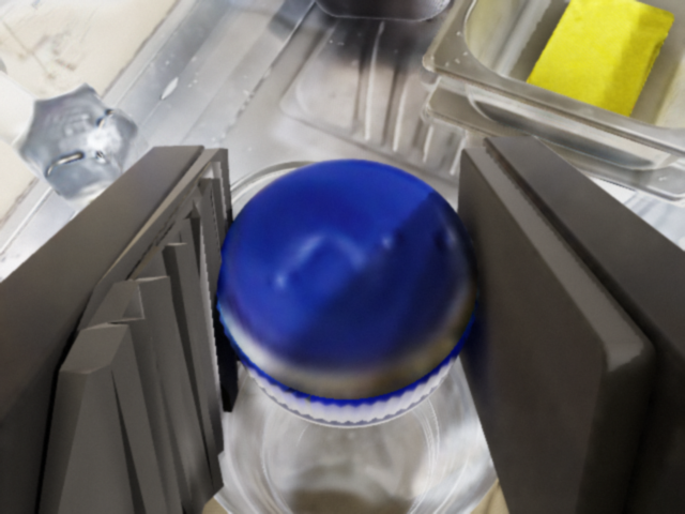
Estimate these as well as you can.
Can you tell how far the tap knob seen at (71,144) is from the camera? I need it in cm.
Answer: 15.7 cm
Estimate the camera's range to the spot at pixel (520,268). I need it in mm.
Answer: 52 mm
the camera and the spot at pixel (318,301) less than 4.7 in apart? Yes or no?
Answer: Yes
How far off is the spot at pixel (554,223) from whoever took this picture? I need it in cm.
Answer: 5.2 cm
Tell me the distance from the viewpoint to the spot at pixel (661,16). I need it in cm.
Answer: 45.1 cm
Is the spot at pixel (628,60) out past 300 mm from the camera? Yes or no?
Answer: Yes
